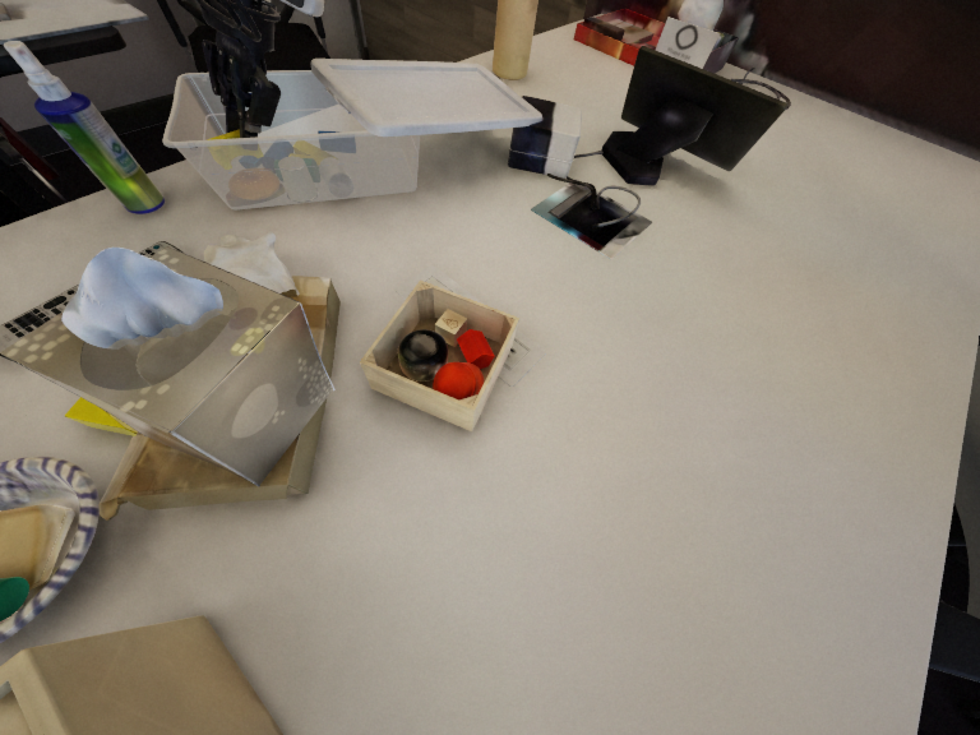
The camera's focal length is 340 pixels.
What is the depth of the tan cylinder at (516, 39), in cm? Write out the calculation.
True size: about 8.7 cm
Edge pixels: (495, 37), (531, 41)
Size in the image = sqrt((531 - 495)^2 + (41 - 37)^2) = 36 px
Distance = focal length * true size / size in the image = 340 * 8.7 / 36 = 82.2 cm
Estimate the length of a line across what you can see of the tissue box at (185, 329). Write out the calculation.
True size: about 13.6 cm
Edge pixels: (140, 432), (215, 265)
Size in the image = sqrt((215 - 140)^2 + (432 - 265)^2) = 183 px
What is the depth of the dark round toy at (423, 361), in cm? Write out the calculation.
True size: about 6.1 cm
Edge pixels: (423, 329), (423, 381)
Size in the image = 381 - 329 = 52 px
Distance = focal length * true size / size in the image = 340 * 6.1 / 52 = 39.9 cm
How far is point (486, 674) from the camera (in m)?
0.29
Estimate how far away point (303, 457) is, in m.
0.33
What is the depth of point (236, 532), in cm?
32.4
